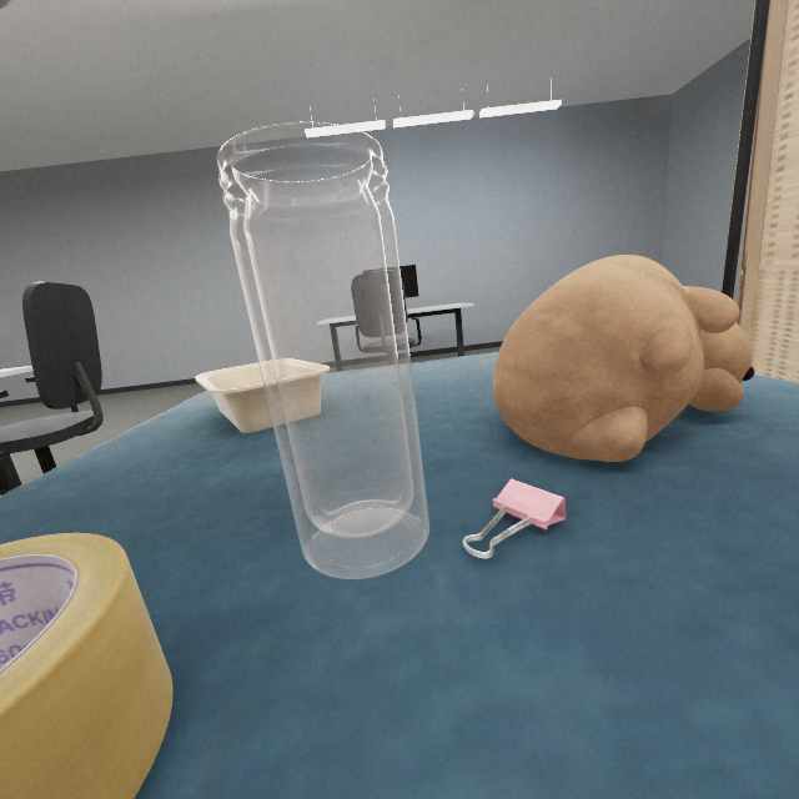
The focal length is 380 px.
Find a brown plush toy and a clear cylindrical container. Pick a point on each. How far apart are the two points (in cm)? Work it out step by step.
Brown plush toy: at (632, 333), depth ≈ 23.0 cm
Clear cylindrical container: at (343, 402), depth ≈ 14.2 cm
Offset in the image plane ≈ 16.7 cm
Depth offset = 23.0 − 14.2 = 8.8 cm
Total distance = √(offset in the image plane² + depth offset²) = √(16.7² + 8.8²) = 18.9 cm
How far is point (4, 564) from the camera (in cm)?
12.5
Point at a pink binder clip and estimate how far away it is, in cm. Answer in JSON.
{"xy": [519, 502], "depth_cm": 19.7}
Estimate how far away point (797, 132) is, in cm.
68.5
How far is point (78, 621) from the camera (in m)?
0.094
